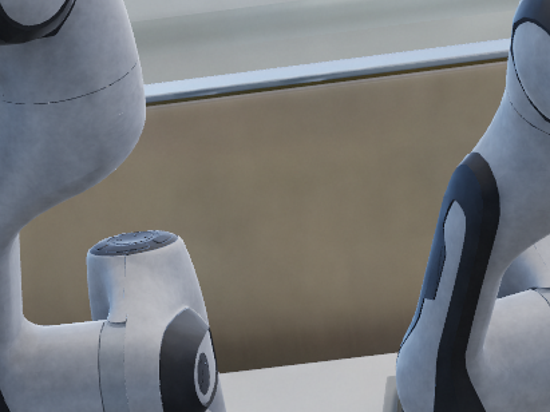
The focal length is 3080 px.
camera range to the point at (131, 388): 7.4 feet.
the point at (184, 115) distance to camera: 9.1 feet.
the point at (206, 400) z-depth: 7.6 feet.
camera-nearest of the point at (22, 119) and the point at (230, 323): The point at (22, 119).
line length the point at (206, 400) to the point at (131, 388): 0.2 feet.
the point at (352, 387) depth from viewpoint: 9.0 feet.
